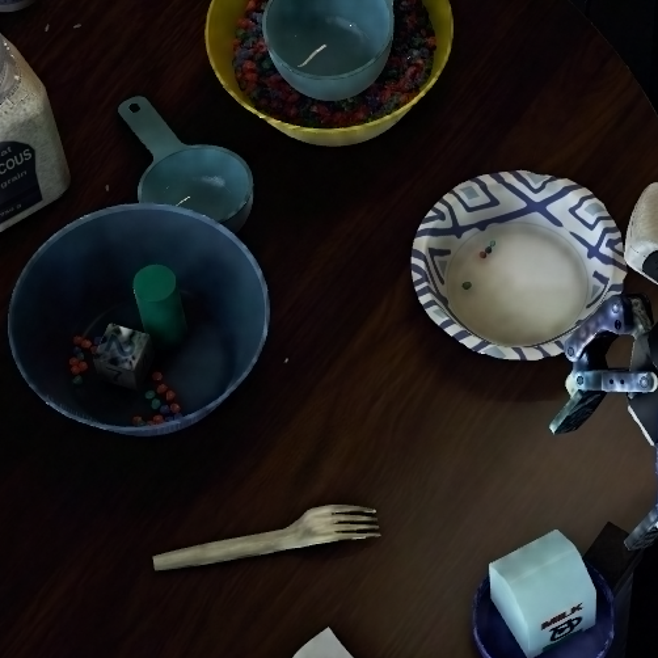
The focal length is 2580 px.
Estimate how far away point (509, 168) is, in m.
1.845
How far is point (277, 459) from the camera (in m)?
1.738
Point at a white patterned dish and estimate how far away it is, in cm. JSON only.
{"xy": [511, 302], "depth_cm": 179.4}
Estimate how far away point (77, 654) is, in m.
1.672
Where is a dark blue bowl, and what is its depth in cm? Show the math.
Position in the image: (105, 254)
Edge pixels: (50, 406), (226, 229)
Size in pixels = sqrt((226 - 50)^2 + (406 - 229)^2) = 250 px
Real size ≈ 16.9 cm
Distance from the camera = focal length * real size / size in pixels = 2580 * 16.9 / 250 = 174.4 cm
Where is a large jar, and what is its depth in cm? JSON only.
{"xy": [1, 168], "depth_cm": 175.2}
